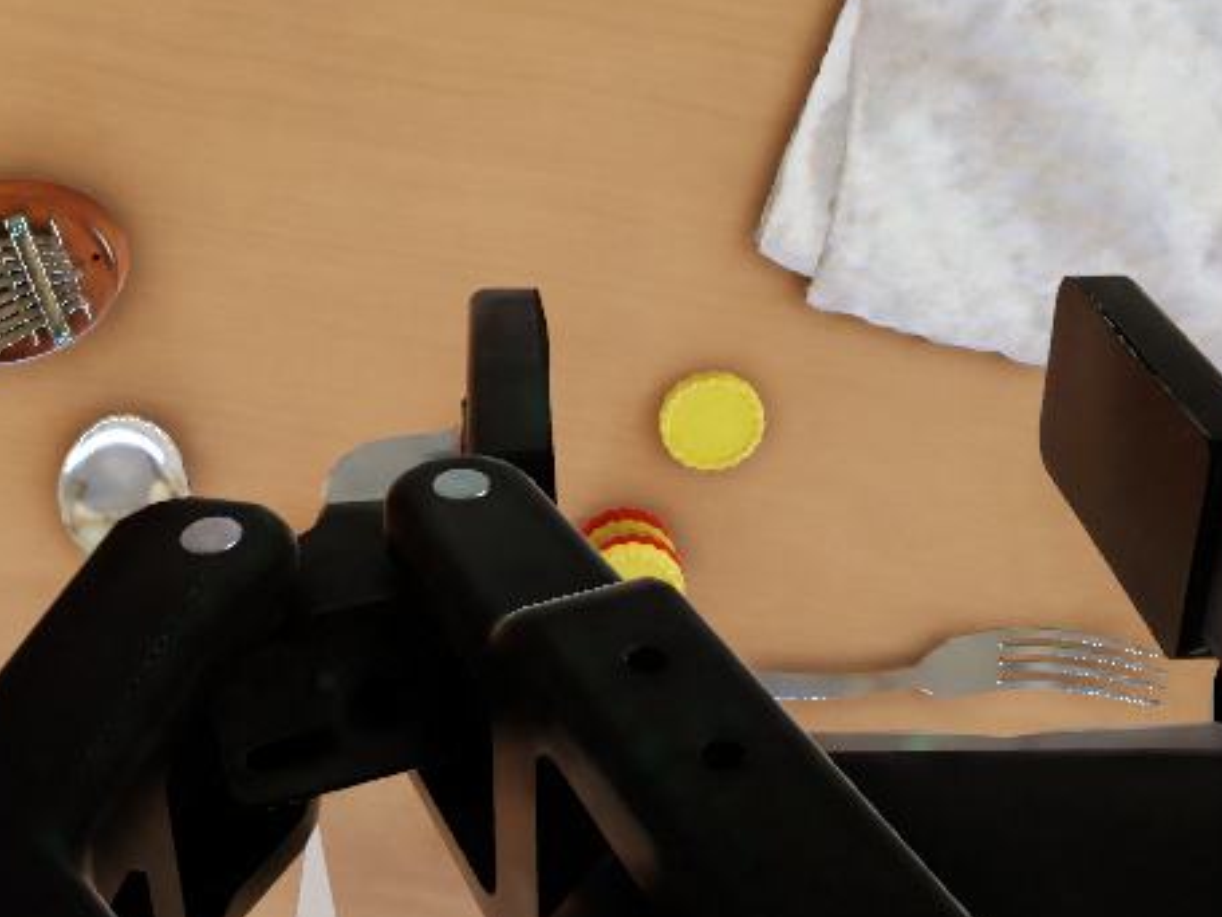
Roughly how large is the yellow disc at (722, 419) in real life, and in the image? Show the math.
Real size ≈ 3.3 cm
Endpoints: (659, 419), (763, 419)
Size in the image = 763 − 659 = 104 px
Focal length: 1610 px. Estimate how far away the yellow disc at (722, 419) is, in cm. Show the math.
Distance from the camera = focal length × real size ÷ size in the image = 1610 × 3.3 ÷ 104 = 51.1 cm
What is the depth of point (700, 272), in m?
0.486
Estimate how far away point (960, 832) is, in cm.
9.0
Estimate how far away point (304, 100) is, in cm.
46.2
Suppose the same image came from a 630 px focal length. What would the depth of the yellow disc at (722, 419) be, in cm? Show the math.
Distance from the camera = focal length × real size ÷ size in the image = 630 × 3.3 ÷ 104 = 20.0 cm
